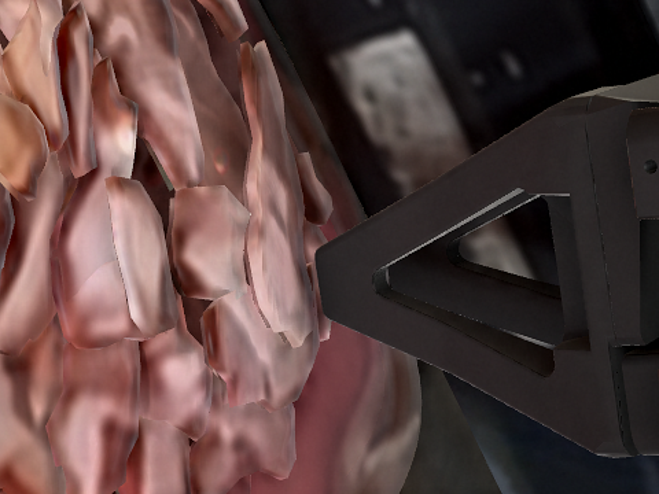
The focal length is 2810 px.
1. So how far is the ham strip at 153,266 from the spot at pixel 551,475?
14.6 cm.
2. How far is the ham strip at 153,266 from me, looking through this camera?
52.7 cm.
3. Depth estimate for the spot at pixel 117,84, please.
52.5 cm.
4. Check whether the distance from the camera to the spot at pixel 470,128 is below 110 cm. Reply YES or NO.
YES.
5. Answer this for the image: the spot at pixel 43,78 closer to the camera than the spot at pixel 551,475? Reply YES or NO.
YES.
6. Which sits further from the lens, the spot at pixel 223,48 or the spot at pixel 644,249?
The spot at pixel 223,48.
